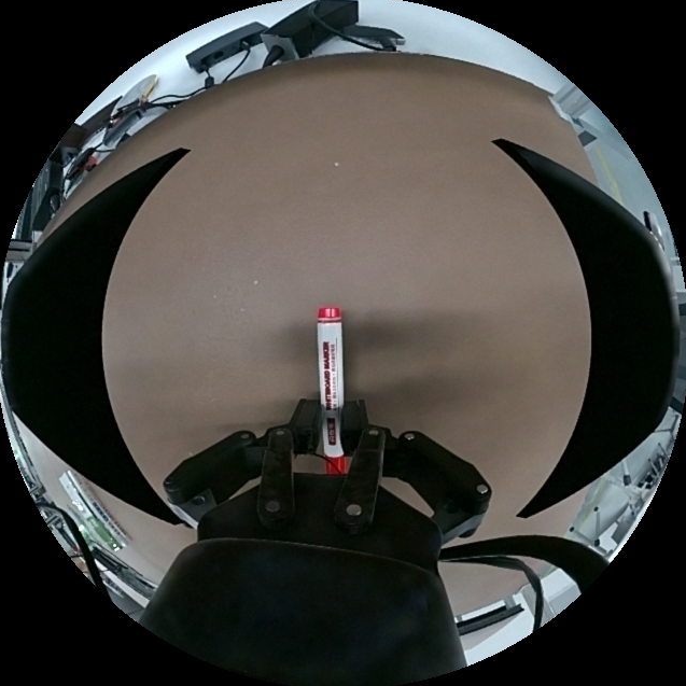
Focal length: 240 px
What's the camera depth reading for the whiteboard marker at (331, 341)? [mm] 159
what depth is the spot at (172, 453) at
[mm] 223
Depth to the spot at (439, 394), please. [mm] 199
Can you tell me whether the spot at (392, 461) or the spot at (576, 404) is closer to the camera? spot at (392, 461)
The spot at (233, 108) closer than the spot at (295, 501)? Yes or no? no
